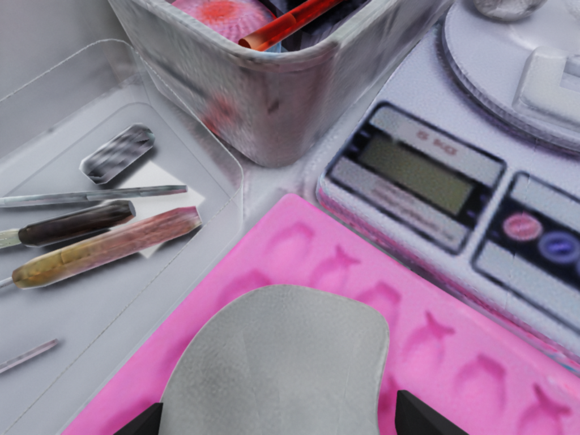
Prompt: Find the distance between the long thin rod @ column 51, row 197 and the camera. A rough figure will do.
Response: about 0.13 meters

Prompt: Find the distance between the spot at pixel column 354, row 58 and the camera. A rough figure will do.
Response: about 0.12 meters

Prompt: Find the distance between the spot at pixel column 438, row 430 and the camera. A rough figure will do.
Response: about 0.07 meters

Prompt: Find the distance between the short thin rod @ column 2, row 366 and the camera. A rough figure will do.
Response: about 0.10 meters

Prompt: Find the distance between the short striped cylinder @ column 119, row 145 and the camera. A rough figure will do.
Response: about 0.14 meters

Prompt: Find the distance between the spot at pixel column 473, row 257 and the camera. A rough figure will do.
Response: about 0.12 meters

